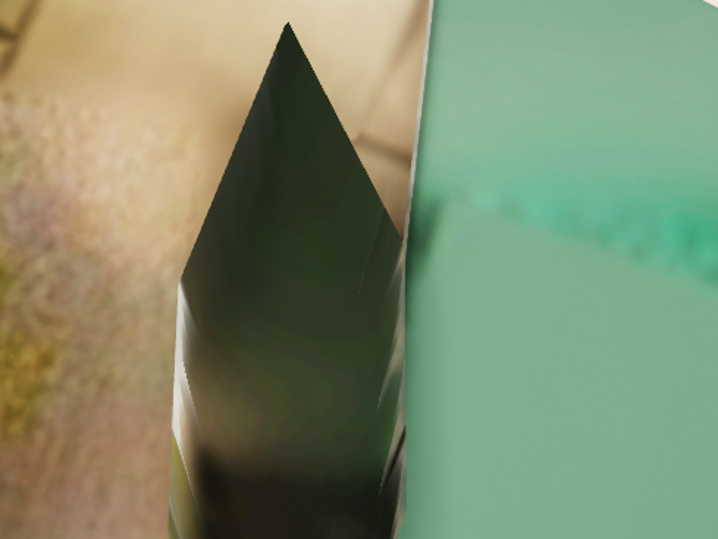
Is the spot at x=116, y=360 less than 7 inches away from where the picture was taken?
A: Yes
B: No
Answer:
B
Is the spot at x=571, y=175 less than 31 inches away from where the picture was taken?
A: No
B: Yes
Answer:
B
Is the spot at x=492, y=31 less than 9 inches away from where the picture was taken?
A: No
B: Yes
Answer:
A
Is the spot at x=356, y=210 less than 6.1 inches away from where the picture was taken?
A: No
B: Yes
Answer:
A
Is the spot at x=190, y=472 less than 5 inches away from where the picture was taken?
A: Yes
B: No
Answer:
B
Is the spot at x=373, y=470 less than 5.2 inches away from where the picture was taken?
A: No
B: Yes
Answer:
A
